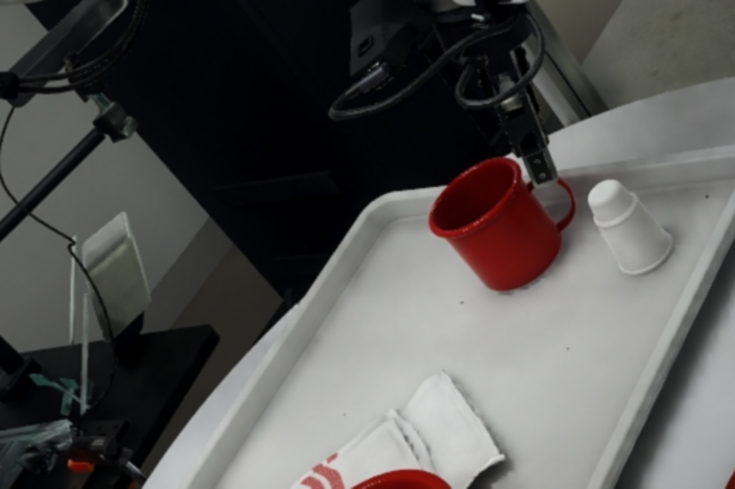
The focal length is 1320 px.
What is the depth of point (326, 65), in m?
2.294
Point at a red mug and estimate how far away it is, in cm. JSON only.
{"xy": [509, 214], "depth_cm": 107.7}
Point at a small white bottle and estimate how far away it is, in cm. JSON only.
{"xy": [610, 212], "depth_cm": 100.2}
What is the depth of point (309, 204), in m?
2.580
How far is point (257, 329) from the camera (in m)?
3.016
